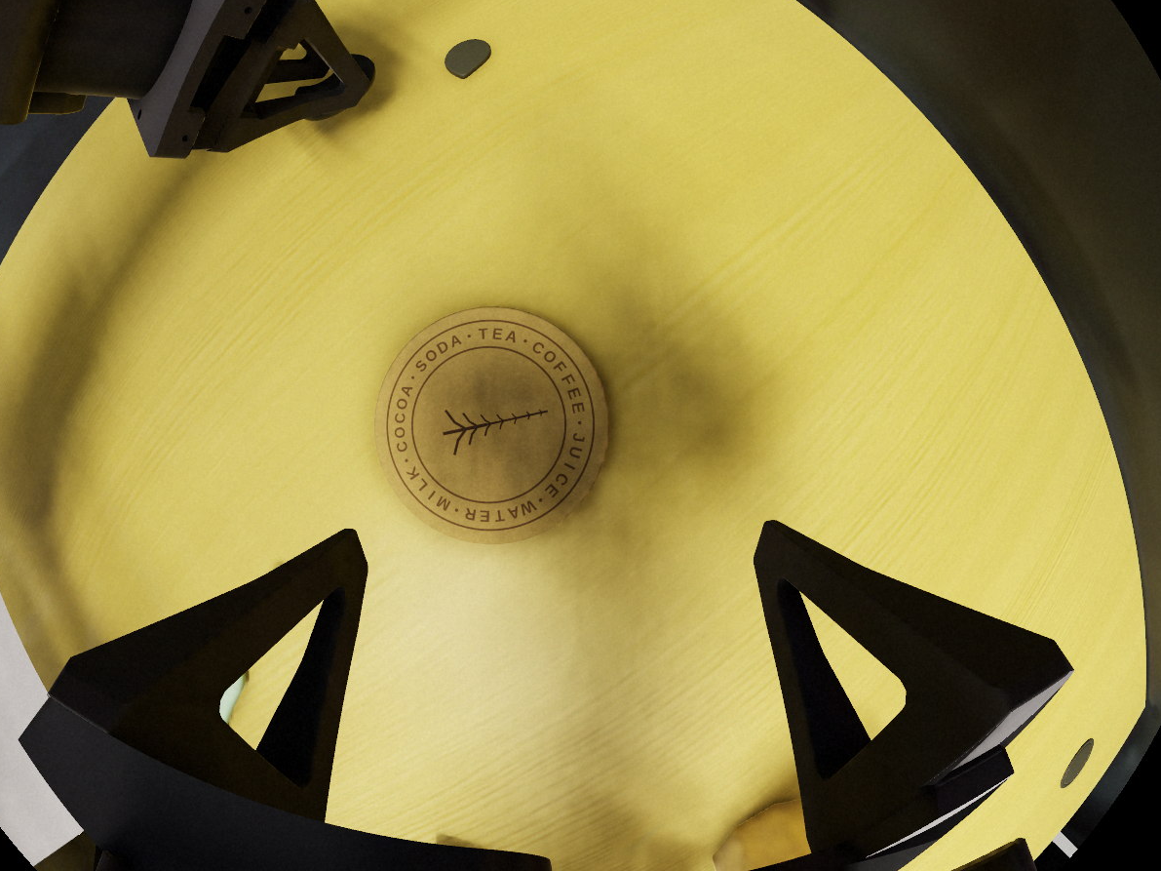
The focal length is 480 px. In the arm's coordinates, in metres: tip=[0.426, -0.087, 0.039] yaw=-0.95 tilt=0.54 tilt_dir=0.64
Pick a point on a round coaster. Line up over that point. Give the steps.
Round coaster: at (534, 428)
Going straight down, the gripper lands at: (562, 508)
Error right in the image ≈ -0.010 m
Error up in the image ≈ 0.032 m
Image right, in the arm's axes = (cos(yaw), sin(yaw)) = (cos(-0.95), sin(-0.95)) = (0.582, -0.813)
Image up, in the arm's axes = (-sin(yaw), cos(yaw)) = (0.813, 0.582)
Move = error right × image right + error up × image up = -0.010 × (0.582, -0.813) + 0.032 × (0.813, 0.582) = (0.020, 0.027) m
New position = tip + move = (0.426, -0.087) + (0.020, 0.027) = (0.446, -0.060) m
Length of the move = √(0.020² + 0.027²) = 0.034 m
Lined up before the move (within 0.02 m)? 0.034 ≥ 0.02, so no
